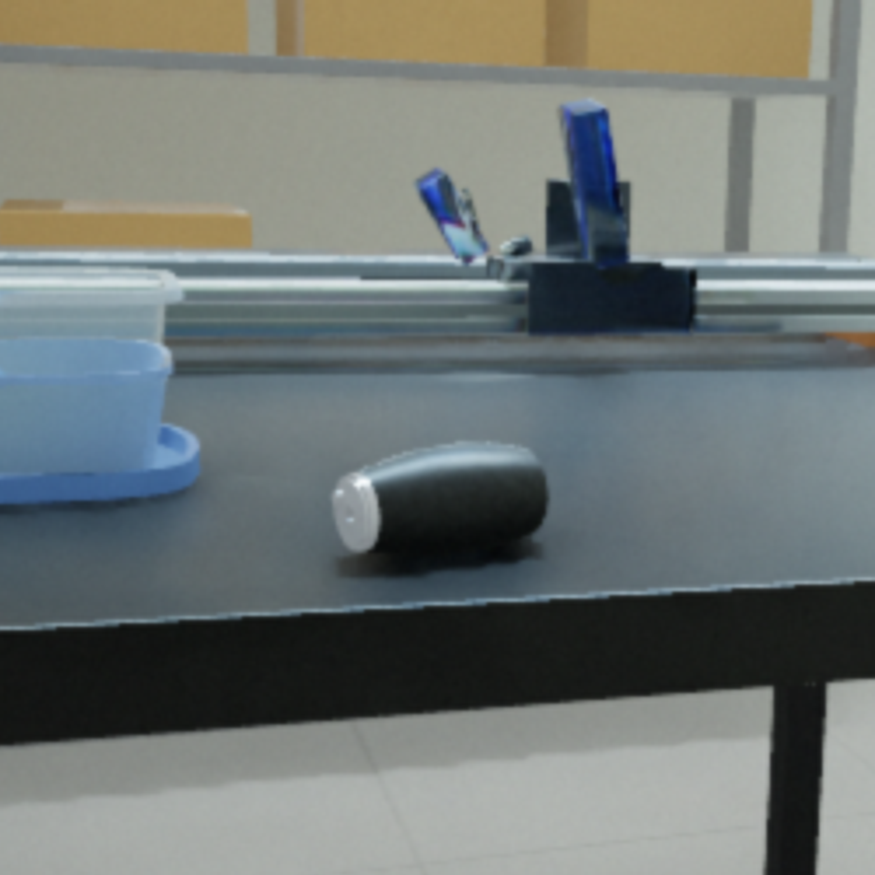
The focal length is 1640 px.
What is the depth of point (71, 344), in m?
0.51
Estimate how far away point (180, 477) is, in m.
0.45
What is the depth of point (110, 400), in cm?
44.0
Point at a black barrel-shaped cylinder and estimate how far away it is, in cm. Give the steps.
Position in the image: (488, 495)
Edge pixels: (332, 500), (548, 500)
Size in the image = 548 − 332 = 216 px
Real size ≈ 5.3 cm
Distance from the camera = focal length × real size ÷ size in the image = 1640 × 5.3 ÷ 216 = 40.2 cm
